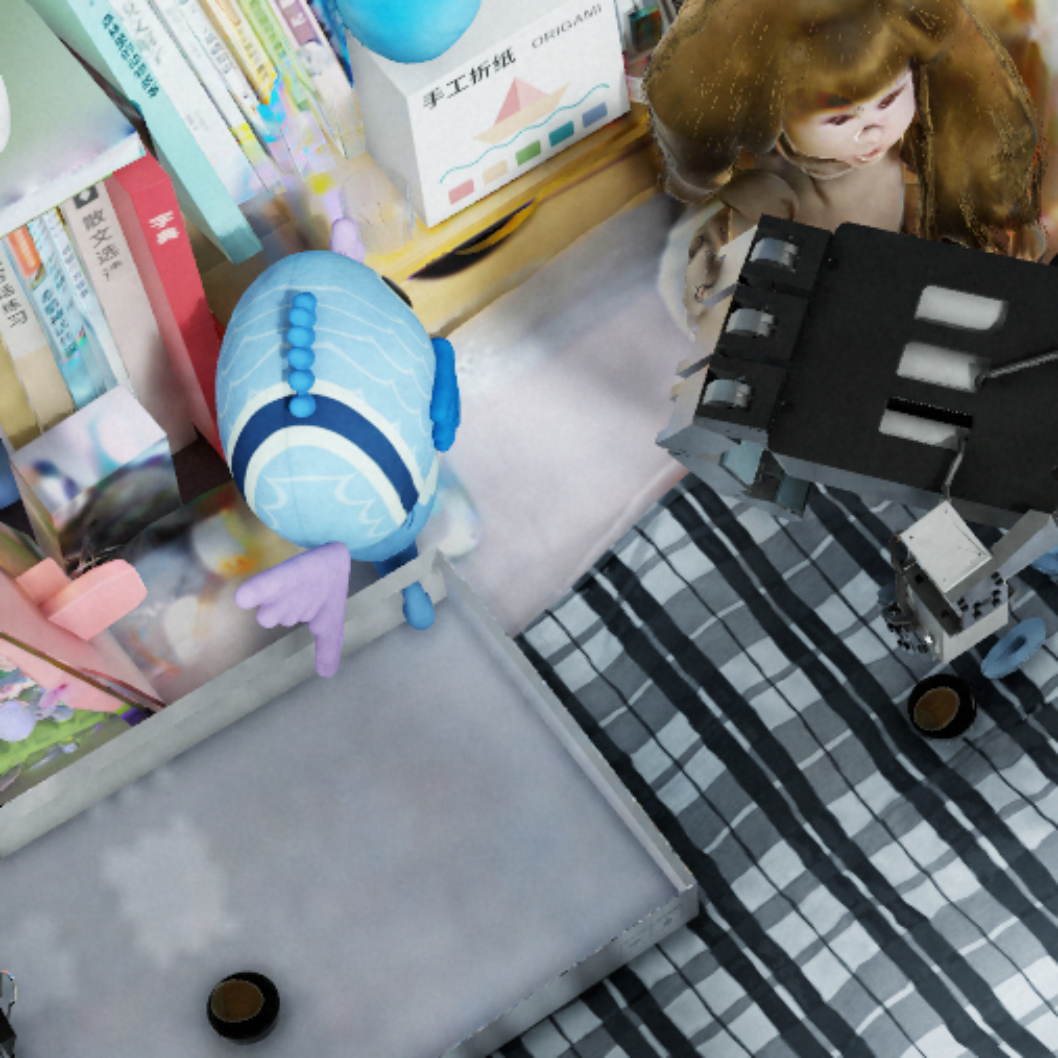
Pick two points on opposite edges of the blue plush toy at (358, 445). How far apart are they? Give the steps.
Physical size: about 10.5 cm
Edge pixels: (225, 458), (454, 436)
Size in the image = sqrt((454 - 225)^2 + (458 - 436)^2) = 230 px
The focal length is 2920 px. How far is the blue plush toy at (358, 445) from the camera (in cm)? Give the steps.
Distance = focal length * physical size / size in the image = 2920 * 10.5 / 230 = 133.3 cm
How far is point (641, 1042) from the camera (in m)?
1.31
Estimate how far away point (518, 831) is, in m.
1.37
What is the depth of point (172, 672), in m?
1.43
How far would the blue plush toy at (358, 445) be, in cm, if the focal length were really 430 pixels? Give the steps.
Distance = focal length * physical size / size in the image = 430 * 10.5 / 230 = 19.6 cm
